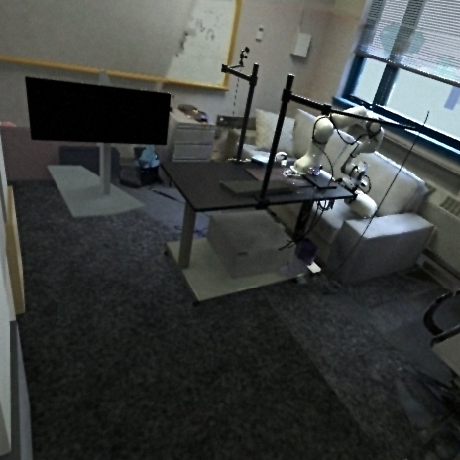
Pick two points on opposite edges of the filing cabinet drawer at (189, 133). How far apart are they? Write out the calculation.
True size ≈ 36.3 cm
Opposite edges: (176, 133), (213, 135)
Size in pixels = sqrt((213 - 176)^2 + (135 - 133)^2) = 37 px
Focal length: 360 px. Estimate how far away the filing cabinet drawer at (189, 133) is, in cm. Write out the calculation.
Depth = focal length * true size / size in pixels = 360 * 36.3 / 37 = 353.2 cm
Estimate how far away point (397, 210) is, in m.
3.047
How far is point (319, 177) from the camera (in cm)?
252.0
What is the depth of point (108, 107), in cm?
149.6
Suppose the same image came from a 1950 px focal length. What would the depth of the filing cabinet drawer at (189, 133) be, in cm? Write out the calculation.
Depth = focal length * true size / size in pixels = 1950 * 36.3 / 37 = 1913.1 cm
